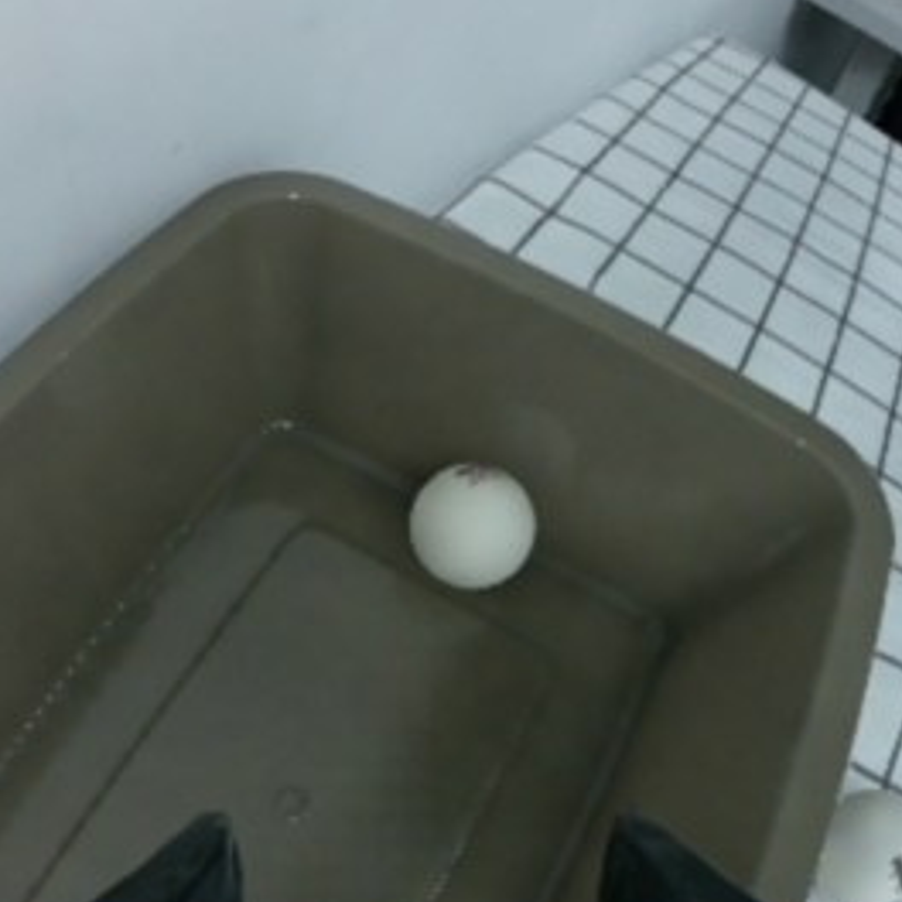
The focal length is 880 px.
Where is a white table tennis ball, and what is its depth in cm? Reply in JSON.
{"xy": [452, 514], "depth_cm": 26.5}
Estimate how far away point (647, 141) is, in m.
0.467
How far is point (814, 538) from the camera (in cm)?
23.9
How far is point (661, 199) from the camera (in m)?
0.437
